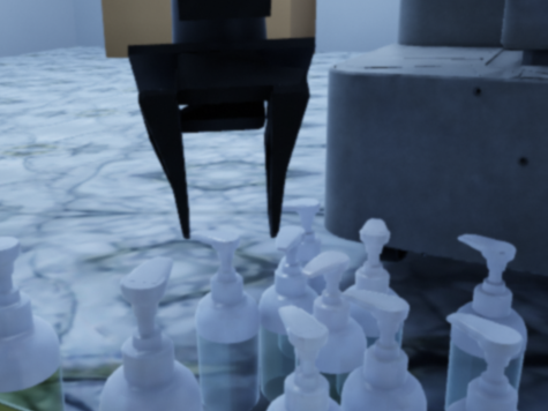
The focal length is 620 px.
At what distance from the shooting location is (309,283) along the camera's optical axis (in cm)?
57.8

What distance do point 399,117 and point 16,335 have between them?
0.440 meters

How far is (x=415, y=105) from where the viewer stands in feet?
2.107

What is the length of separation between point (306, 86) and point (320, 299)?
0.653ft

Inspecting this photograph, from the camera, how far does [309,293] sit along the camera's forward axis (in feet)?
1.734

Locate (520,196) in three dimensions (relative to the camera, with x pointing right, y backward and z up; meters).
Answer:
(0.236, -0.629, 0.009)

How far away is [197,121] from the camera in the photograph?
14.72 inches

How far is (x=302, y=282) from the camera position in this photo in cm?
52.0

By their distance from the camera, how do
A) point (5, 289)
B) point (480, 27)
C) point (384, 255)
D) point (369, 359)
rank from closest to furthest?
point (5, 289), point (369, 359), point (384, 255), point (480, 27)

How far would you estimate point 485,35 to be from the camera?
0.852 m

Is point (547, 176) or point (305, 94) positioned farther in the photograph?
point (547, 176)

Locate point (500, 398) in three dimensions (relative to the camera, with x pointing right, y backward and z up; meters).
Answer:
(0.128, -0.374, -0.110)

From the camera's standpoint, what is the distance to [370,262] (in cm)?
52.1

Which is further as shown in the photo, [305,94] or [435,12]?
[435,12]

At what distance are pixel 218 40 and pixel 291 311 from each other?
168 mm

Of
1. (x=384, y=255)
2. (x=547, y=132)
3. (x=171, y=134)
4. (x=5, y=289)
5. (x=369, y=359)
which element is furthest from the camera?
(x=384, y=255)

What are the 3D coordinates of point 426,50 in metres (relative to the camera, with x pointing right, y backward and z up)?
(0.200, -0.848, 0.206)

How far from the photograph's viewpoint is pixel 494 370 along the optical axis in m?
0.374

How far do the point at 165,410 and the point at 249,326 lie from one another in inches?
7.98

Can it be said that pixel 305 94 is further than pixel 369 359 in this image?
No

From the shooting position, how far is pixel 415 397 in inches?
16.12

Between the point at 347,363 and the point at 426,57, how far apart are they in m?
0.441
